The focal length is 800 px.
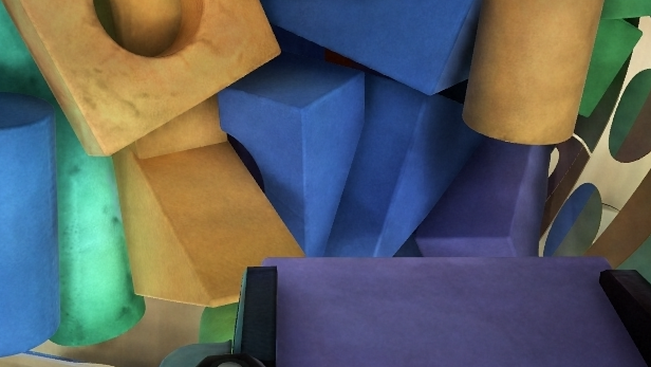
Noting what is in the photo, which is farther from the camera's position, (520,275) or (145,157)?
(145,157)

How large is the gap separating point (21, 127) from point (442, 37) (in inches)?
5.26

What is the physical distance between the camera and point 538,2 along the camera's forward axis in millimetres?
247

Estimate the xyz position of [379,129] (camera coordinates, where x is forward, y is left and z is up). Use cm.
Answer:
(29.0, -2.0, 2.0)

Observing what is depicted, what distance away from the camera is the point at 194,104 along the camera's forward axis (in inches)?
10.18

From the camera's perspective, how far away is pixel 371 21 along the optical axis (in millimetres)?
268

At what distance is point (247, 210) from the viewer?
0.852 feet

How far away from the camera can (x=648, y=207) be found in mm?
279

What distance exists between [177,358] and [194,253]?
11.1 centimetres

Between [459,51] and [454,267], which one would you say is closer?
[454,267]

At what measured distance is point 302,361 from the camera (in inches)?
5.57

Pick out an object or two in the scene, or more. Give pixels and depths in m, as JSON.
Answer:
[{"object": "orange block", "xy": [174, 242], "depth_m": 0.244}, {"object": "orange cylinder", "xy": [526, 31], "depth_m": 0.252}]

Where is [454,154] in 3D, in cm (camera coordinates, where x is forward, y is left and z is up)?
(31.3, -5.0, 1.1)

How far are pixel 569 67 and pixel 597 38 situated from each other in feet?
0.150

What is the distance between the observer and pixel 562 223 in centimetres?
31.8

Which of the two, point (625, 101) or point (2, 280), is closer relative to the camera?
point (2, 280)

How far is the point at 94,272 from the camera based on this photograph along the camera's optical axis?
0.278 m
